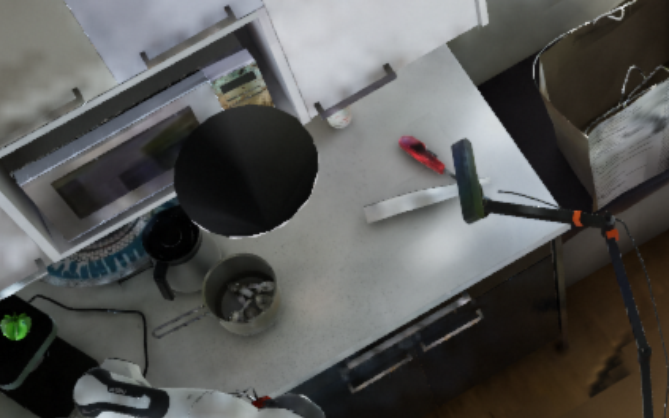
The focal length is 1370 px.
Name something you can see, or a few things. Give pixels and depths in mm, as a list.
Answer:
- paper bag (655, 41): 3565 mm
- steel saucepan (220, 271): 3148 mm

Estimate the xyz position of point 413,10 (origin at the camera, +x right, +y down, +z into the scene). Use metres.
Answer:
(0.153, -0.382, 2.644)

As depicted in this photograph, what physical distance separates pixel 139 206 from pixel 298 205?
1317 mm

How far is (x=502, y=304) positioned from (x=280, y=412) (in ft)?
3.370

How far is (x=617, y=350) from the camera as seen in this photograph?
3.911 metres

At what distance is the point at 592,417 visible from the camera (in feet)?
12.610

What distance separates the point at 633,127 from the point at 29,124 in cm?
151.6

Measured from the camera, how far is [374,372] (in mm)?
3344

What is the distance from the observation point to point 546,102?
3.159m

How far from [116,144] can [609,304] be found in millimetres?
1918

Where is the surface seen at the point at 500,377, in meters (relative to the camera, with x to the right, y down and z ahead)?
(0.482, 0.490, 3.941)

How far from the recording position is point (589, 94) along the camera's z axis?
3.550 m

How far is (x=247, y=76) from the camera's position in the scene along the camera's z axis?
2553mm

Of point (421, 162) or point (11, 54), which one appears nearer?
point (11, 54)

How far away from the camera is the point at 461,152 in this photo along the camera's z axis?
8.620 feet

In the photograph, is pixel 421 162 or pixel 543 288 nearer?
pixel 421 162

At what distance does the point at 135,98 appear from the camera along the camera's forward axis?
2520 millimetres

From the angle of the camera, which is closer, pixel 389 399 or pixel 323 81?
pixel 323 81
